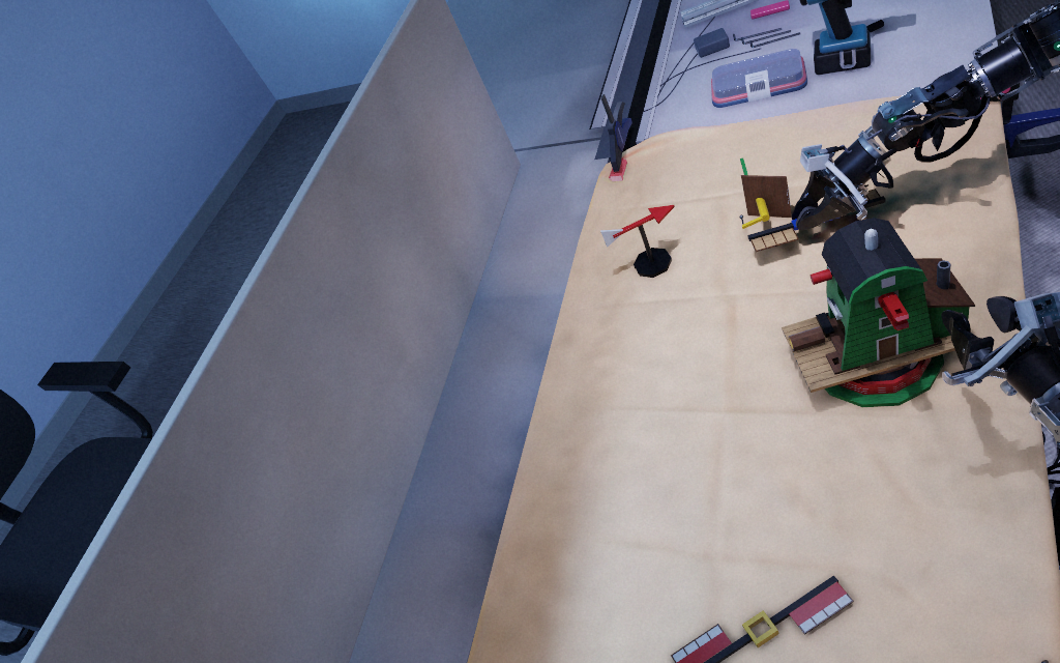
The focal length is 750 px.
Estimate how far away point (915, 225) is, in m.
1.194
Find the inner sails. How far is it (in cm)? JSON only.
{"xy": [783, 235], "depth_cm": 122.2}
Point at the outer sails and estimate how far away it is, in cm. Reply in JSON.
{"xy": [817, 601], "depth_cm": 89.0}
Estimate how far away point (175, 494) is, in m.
0.810
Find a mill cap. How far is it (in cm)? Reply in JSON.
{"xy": [869, 257], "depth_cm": 89.6}
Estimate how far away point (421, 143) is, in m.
1.303
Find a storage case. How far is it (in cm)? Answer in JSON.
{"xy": [741, 82], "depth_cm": 152.6}
